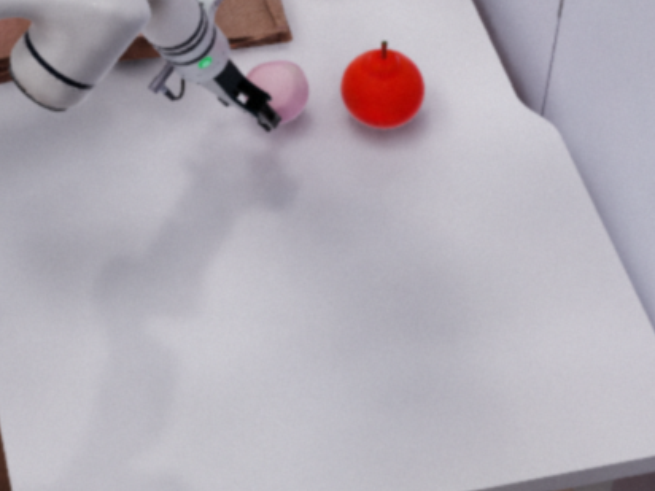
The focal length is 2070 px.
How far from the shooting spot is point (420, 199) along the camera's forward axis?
2.023m

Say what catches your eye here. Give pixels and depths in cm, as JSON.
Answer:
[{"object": "round red fruit", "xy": [388, 75], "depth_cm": 203.5}]

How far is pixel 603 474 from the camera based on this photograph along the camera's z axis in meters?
1.835

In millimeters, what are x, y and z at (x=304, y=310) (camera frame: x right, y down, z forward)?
(-21, 60, 1924)

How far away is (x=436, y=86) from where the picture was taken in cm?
212.9

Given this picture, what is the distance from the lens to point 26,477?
1.787 meters

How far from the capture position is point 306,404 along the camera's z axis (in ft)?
6.079

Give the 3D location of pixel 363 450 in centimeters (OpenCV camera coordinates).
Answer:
(3.1, 17.8, 182.3)

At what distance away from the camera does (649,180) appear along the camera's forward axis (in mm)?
1885

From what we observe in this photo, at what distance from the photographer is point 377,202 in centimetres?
201.8

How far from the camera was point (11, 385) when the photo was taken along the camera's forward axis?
6.074 ft
